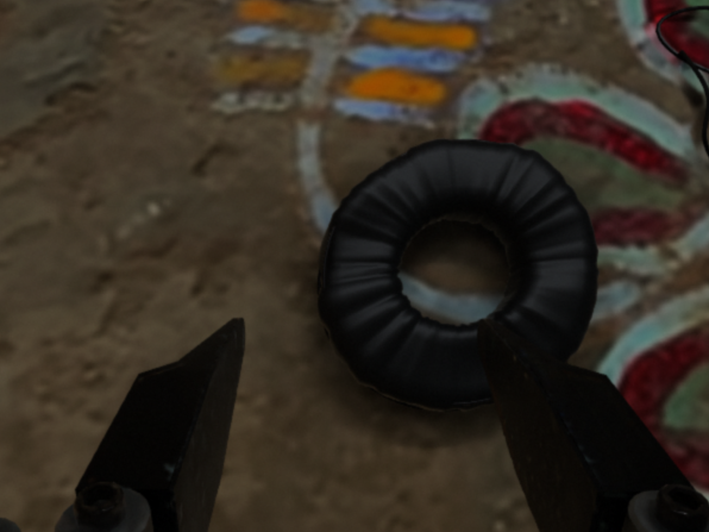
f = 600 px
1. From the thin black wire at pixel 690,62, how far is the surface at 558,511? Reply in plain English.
Somewhere around 185 mm.
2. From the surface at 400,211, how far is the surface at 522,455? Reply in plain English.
Somewhere around 90 mm.
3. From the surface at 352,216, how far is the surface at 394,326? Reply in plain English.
Somewhere around 35 mm.
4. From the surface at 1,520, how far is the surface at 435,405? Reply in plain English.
Somewhere around 120 mm.
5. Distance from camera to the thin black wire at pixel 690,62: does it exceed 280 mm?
No
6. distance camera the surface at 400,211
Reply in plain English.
About 176 mm from the camera.
